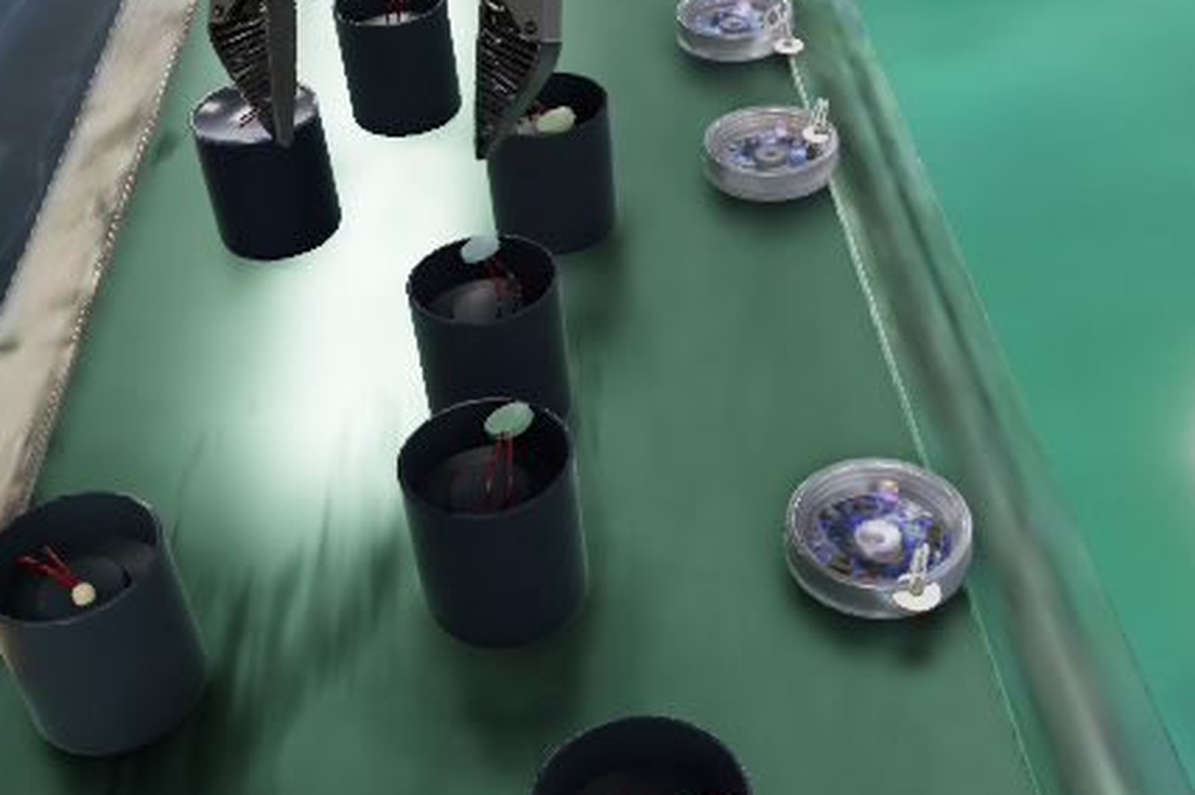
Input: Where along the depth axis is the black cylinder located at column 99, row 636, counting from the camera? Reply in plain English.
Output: Looks like 50.0 centimetres.
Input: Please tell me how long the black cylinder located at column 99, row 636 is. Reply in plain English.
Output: It's about 9.1 centimetres long.
